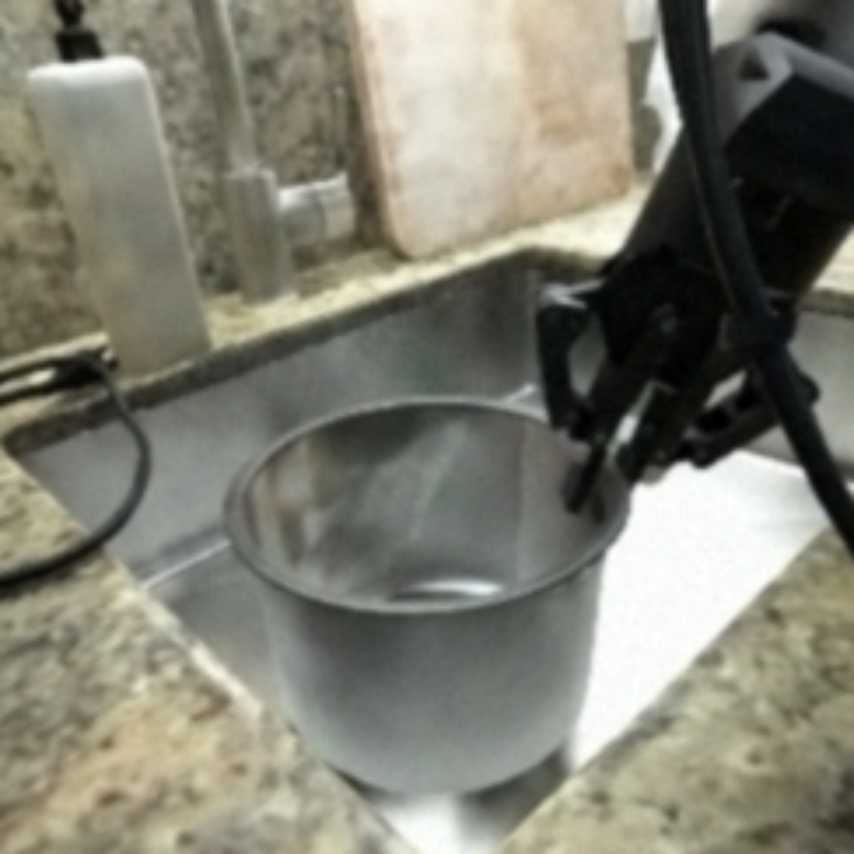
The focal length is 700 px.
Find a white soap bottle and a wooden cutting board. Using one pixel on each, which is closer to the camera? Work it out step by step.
White soap bottle: pixel (124, 264), depth ≈ 44.1 cm
Wooden cutting board: pixel (498, 50), depth ≈ 66.9 cm
Comparison: 44.1 < 66.9
Closer to the camera: white soap bottle
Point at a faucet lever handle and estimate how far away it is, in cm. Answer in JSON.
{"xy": [337, 194], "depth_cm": 58.4}
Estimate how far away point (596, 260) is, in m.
0.65
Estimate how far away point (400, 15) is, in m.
0.59
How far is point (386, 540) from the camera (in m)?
0.48
